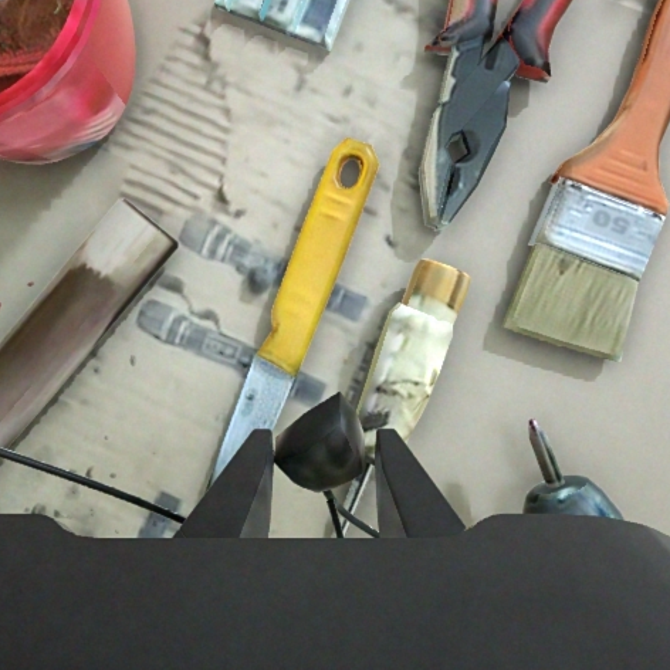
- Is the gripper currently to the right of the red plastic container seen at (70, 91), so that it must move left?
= Yes
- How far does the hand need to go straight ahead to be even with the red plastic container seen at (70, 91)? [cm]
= 14.1
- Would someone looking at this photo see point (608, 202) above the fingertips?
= Yes
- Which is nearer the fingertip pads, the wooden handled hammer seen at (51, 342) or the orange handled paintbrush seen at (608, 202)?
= wooden handled hammer
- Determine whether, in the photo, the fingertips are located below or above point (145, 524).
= Above
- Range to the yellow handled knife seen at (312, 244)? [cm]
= 28.1
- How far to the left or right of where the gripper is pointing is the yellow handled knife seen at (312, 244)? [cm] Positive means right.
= -0.4
